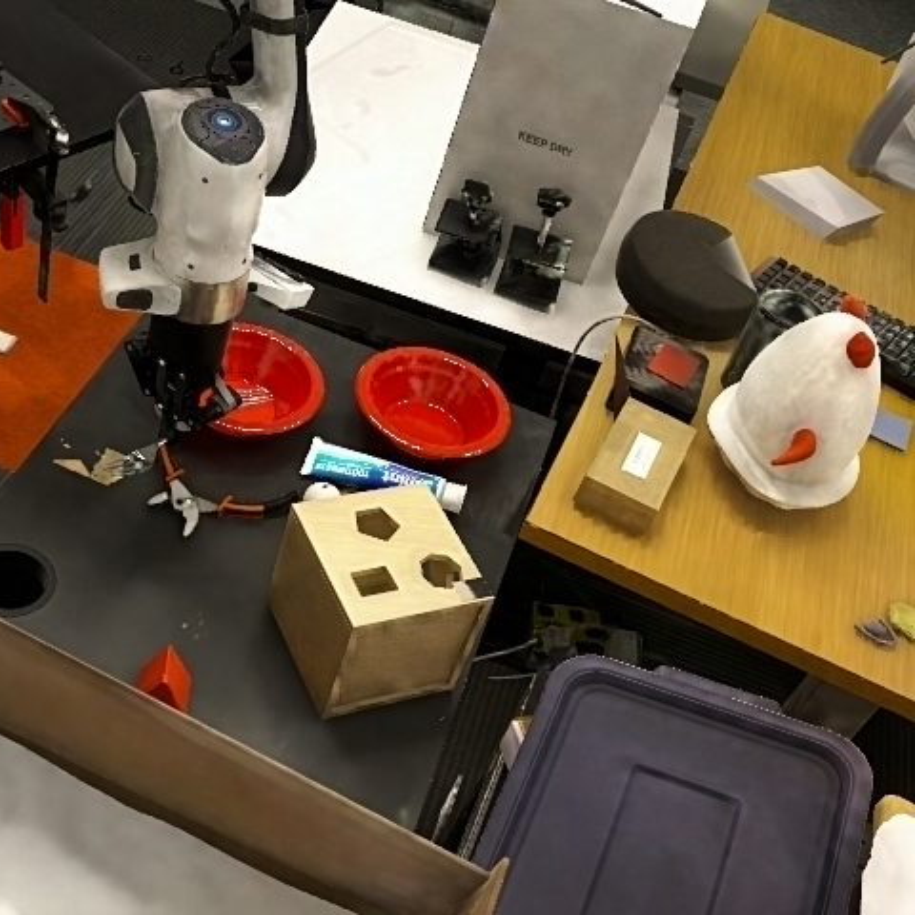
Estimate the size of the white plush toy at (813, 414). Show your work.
Physical span ≈ 18.1 cm
Opposite edges: (728, 465), (880, 375)
Apparent span = √((880 − 728)² + (465 − 375)²) = 177 px
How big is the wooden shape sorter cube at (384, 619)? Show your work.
Physical span ≈ 19.8 cm
Opposite edges: (355, 493), (403, 699)
Apparent span = √((403 − 355)² + (699 − 493)²) = 212 px
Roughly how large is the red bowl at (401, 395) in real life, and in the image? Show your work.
Physical span ≈ 17.8 cm
Opposite edges: (360, 368), (503, 439)
Apparent span = √((503 − 360)² + (439 − 368)²) = 160 px
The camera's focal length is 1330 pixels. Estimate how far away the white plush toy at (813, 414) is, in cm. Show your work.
Distance = focal length × physical span / apparent span = 1330 × 18.1 / 177 = 136.0 cm
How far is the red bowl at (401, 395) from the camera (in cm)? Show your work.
Distance = focal length × physical span / apparent span = 1330 × 17.8 / 160 = 148.0 cm
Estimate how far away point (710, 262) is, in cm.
172.3
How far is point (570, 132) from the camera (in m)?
1.790
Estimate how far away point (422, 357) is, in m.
1.533
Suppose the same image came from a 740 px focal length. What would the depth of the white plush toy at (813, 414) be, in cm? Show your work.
Distance = focal length × physical span / apparent span = 740 × 18.1 / 177 = 75.7 cm
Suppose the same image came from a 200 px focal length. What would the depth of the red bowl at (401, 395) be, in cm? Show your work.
Distance = focal length × physical span / apparent span = 200 × 17.8 / 160 = 22.2 cm
